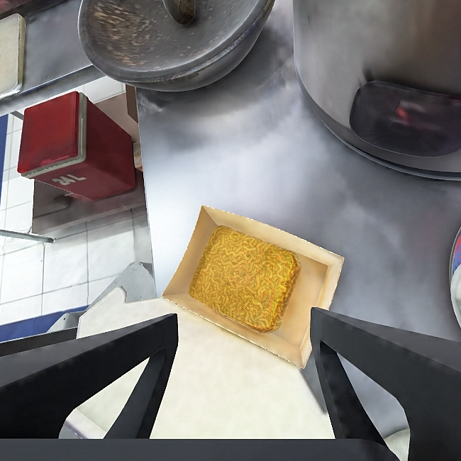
Operator: What lateral correction lines the TCP up with pixel [96, 313] (centimetres)? Leave out the unit. Use signs: + is right.
Robot: -16.6
Operator: sideways and vertical correction to aim the gripper at pixel [440, 43] (centimetres)? Leave out the unit. Positive means right and down.
Robot: [13.1, -15.3]
Operator: offset fingertips→pixel [176, 102], gripper frame, all three axes
(in centimetres) Leave out the unit. Count right and down and forward as positive.
Robot: [-13.1, -20.2, 36.6]
Operator: Compute the distance along the gripper's forward axis from the finger tips to pixel [440, 43]. (in centimetres) Leave out the unit.
Robot: 8.4
